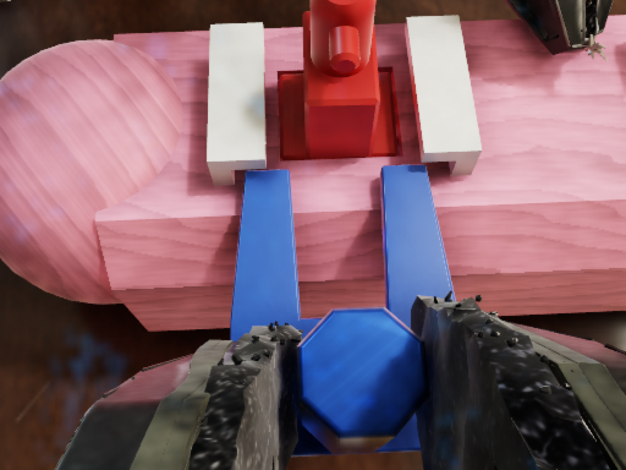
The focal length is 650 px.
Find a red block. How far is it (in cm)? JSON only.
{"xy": [335, 66], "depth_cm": 7.7}
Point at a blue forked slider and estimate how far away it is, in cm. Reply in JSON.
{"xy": [383, 356], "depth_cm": 5.9}
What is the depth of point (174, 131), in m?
0.10
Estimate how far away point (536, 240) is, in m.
0.10
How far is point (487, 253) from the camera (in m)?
0.10
